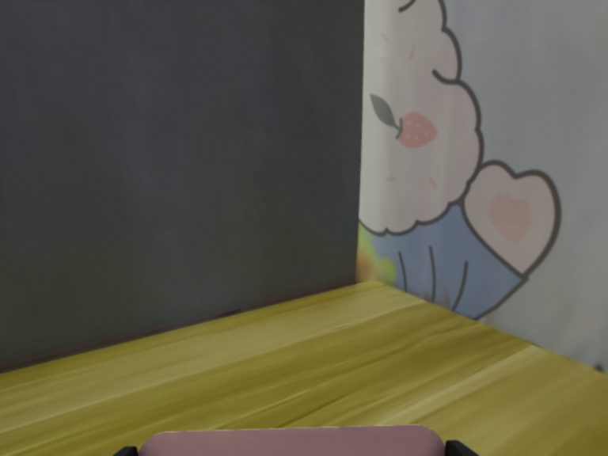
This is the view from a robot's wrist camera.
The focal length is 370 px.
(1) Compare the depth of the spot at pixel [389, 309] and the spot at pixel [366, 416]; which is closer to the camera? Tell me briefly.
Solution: That would be the spot at pixel [366, 416].
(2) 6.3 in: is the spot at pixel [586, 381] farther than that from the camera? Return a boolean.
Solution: true
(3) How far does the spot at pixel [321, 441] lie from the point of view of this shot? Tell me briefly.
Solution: 3.7 in, roughly.
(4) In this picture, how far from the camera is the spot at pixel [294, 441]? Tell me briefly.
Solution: About 3.7 in from the camera.
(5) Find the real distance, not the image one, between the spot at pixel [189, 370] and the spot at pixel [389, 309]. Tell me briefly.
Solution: That's roughly 9.5 in.
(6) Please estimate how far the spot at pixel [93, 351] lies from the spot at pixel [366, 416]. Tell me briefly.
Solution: The distance is about 11.0 in.
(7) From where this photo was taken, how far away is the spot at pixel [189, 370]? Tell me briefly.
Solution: 13.3 in, roughly.
